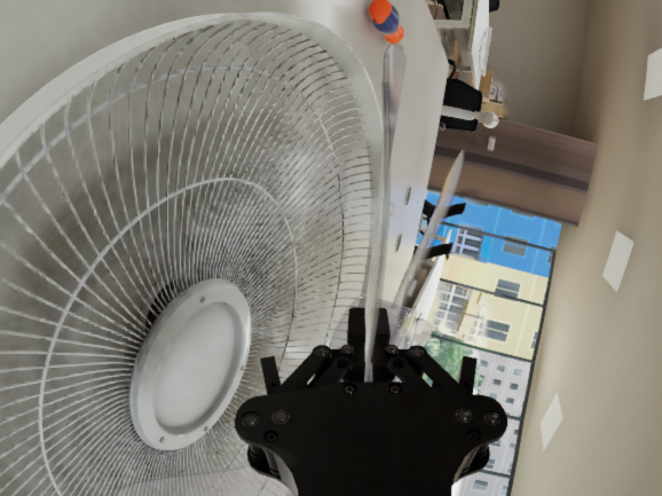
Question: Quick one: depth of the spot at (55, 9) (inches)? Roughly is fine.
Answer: 4

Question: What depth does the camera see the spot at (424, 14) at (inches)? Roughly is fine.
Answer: 26

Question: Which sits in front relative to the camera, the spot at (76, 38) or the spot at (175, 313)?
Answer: spot at (76, 38)

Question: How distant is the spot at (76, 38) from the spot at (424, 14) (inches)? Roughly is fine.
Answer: 29

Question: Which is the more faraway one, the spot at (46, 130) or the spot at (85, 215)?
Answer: spot at (85, 215)

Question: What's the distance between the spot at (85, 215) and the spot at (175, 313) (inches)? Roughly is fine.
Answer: 3

